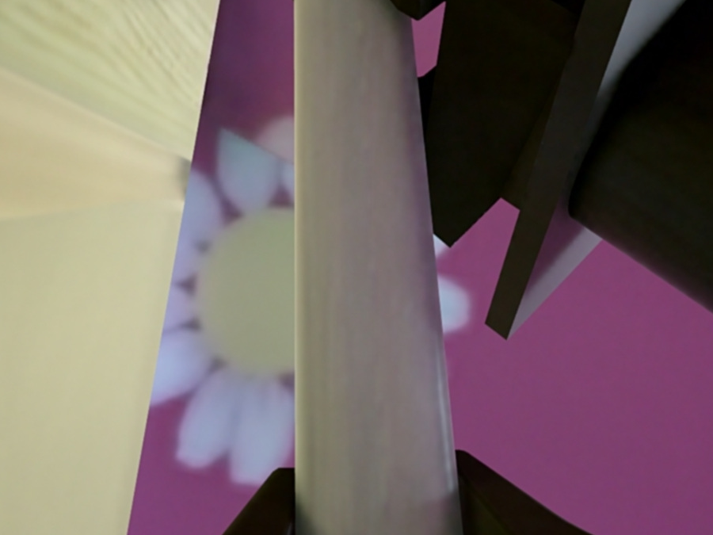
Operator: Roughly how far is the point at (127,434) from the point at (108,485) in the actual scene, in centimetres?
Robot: Approx. 2.8 centimetres
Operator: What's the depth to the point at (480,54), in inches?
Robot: Approx. 5.6 inches
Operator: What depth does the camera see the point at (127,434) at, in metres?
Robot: Approx. 0.446 metres
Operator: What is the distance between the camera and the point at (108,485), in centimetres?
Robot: Approx. 42.8 centimetres
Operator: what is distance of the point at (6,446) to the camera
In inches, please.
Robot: Approx. 11.9 inches
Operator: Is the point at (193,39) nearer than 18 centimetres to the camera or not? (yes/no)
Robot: No
